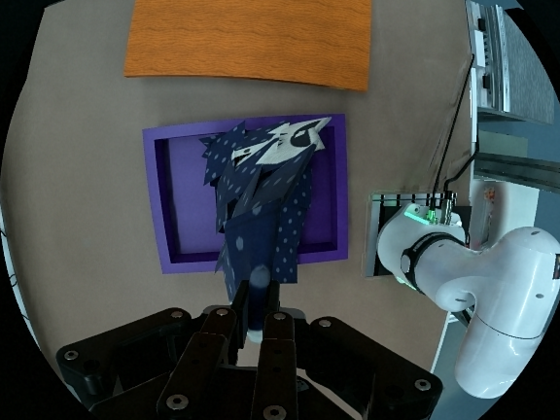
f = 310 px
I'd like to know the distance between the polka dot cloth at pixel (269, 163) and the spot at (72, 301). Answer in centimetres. Estimated: 68.4 centimetres.
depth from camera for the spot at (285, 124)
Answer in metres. Maybe 0.408 metres.
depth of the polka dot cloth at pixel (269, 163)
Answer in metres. About 0.290 metres.
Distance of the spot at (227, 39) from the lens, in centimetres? Its depth is about 47.6 centimetres.
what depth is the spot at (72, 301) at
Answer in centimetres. Its depth is about 63.3 centimetres.
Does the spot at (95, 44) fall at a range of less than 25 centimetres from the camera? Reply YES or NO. NO
